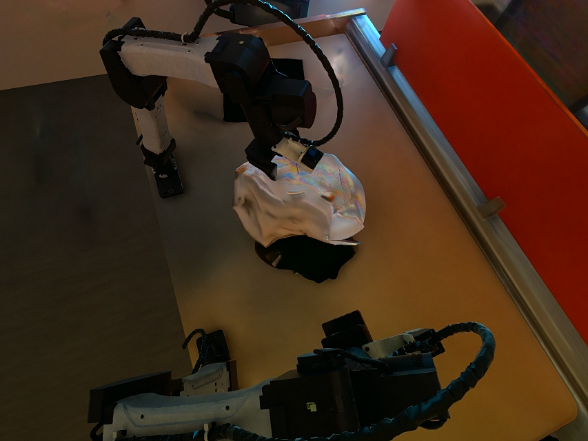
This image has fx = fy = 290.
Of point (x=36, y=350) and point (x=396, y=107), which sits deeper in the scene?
Of point (x=36, y=350) and point (x=396, y=107), the one with the larger depth is point (x=36, y=350).

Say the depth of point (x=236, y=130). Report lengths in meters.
From the viewpoint of this photo, point (x=236, y=130) is 1.01 meters away.

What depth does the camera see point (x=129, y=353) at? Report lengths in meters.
The range from the camera to point (x=129, y=353) is 1.36 meters.

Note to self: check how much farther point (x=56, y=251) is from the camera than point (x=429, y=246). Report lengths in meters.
Behind point (x=429, y=246), at a greater camera distance, sits point (x=56, y=251), by 0.58 meters.

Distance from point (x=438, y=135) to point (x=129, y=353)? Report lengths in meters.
A string stretched from point (x=129, y=353) to point (x=438, y=135) would measure 1.63 meters.

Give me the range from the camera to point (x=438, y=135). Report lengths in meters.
In this image, the depth of point (x=438, y=135) is roughly 1.02 meters.

